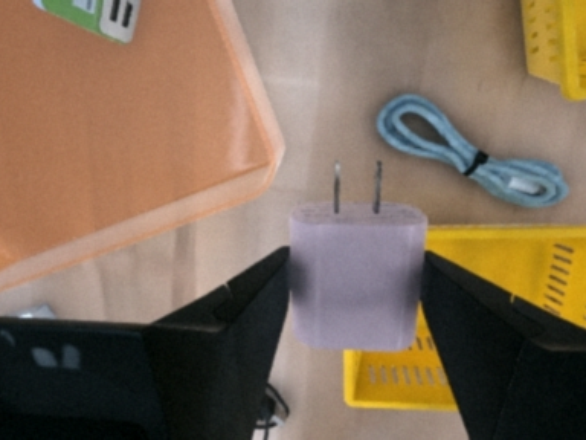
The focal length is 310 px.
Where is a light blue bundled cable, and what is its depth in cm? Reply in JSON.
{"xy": [540, 181], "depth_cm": 18.1}
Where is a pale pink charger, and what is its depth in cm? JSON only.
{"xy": [330, 269], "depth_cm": 9.3}
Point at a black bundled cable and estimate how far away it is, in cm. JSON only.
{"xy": [275, 414], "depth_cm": 24.6}
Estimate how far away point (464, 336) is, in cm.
7.3
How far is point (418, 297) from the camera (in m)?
0.099
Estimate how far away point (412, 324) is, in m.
0.099
